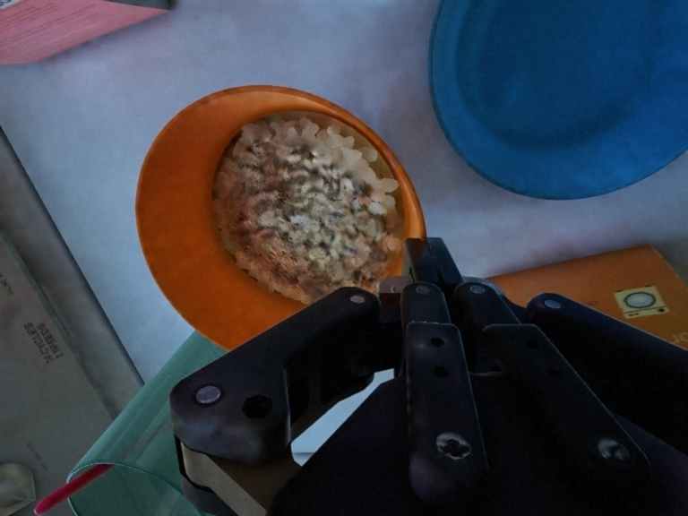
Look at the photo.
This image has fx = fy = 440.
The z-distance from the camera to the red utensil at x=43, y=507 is 191 millimetres.
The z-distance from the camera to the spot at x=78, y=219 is 319 millimetres.
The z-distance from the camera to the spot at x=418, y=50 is 227 millimetres.
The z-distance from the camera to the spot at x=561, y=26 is 208 millimetres.
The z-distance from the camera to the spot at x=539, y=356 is 90 millimetres.
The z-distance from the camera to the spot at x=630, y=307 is 210 millimetres.
